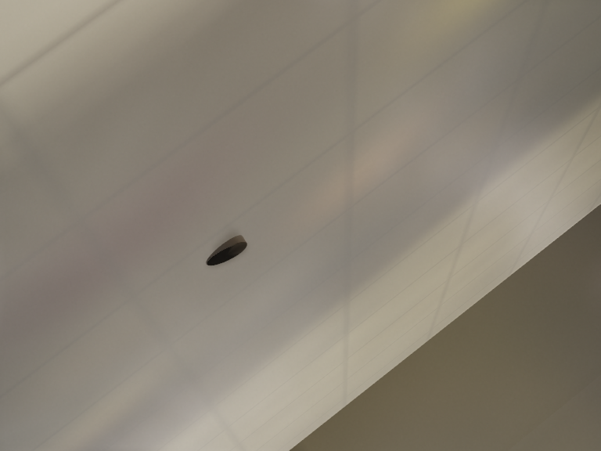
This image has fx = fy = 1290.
Compute the depth of pixel 220,261 in camera coordinates. Measure in millimeters.
Its depth is about 778 millimeters.
Compute the depth of pixel 225,258 in camera coordinates. Measure in millimeters.
Its depth is about 777 millimeters.
Compute the depth of pixel 221,259 in camera coordinates. Measure in millimeters.
Its depth is about 775 millimeters.
Compute the depth of pixel 240,251 in camera coordinates. Measure in millimeters.
Its depth is about 779 millimeters.
Compute the depth of pixel 227,255 in camera coordinates. Measure in millimeters.
Its depth is about 773 millimeters.
Compute the depth of pixel 225,259 in camera coordinates. Measure in millimeters.
Its depth is about 779 millimeters.
